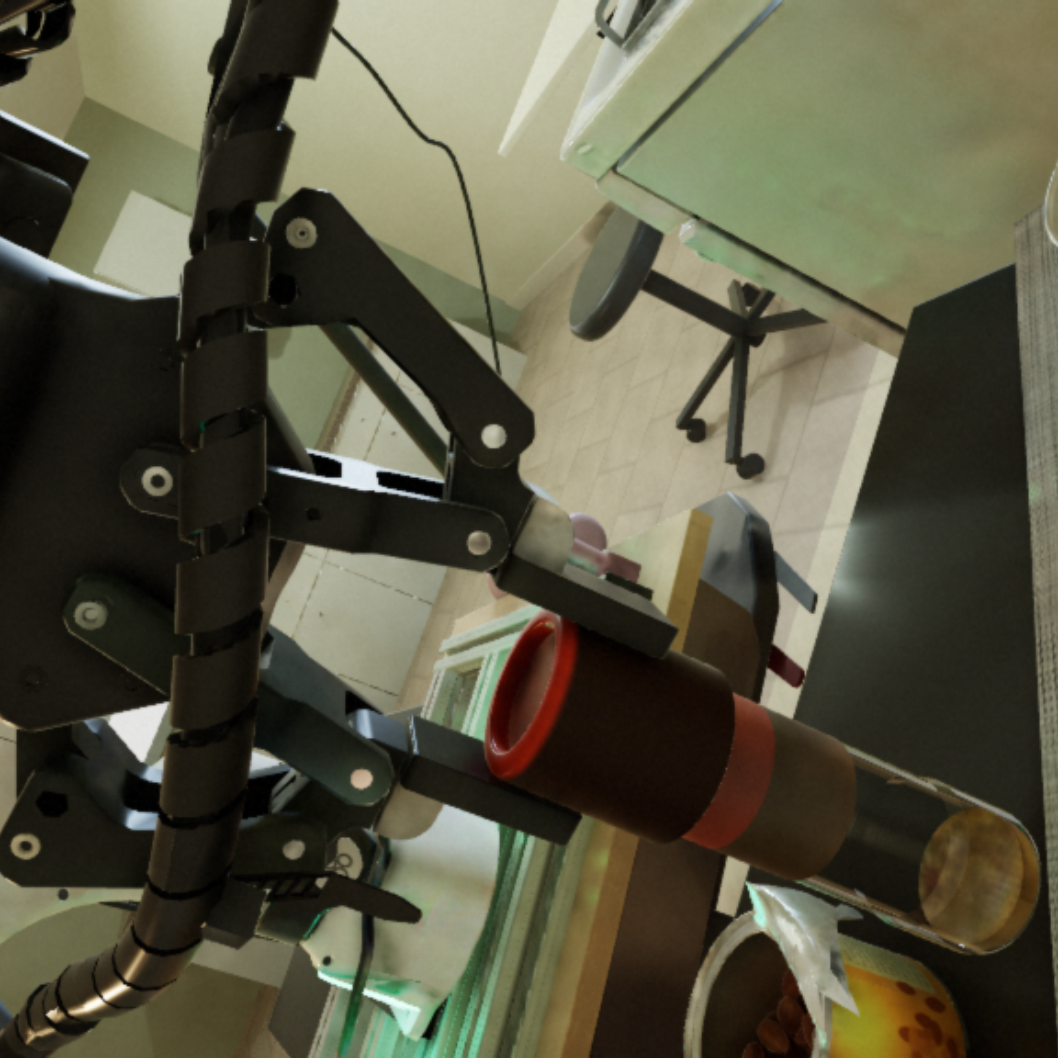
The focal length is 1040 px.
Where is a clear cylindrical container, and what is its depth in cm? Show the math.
Location: (981, 889)
Endpoints: (843, 899), (898, 768)
Size in the image = sqrt((898 - 843)**2 + (899 - 768)**2) = 142 px
True size ~ 3.0 cm
Distance = focal length * true size / size in the image = 1040 * 3.0 / 142 = 22.0 cm
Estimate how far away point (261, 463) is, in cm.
13.6
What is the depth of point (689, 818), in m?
0.201
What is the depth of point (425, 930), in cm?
70.1
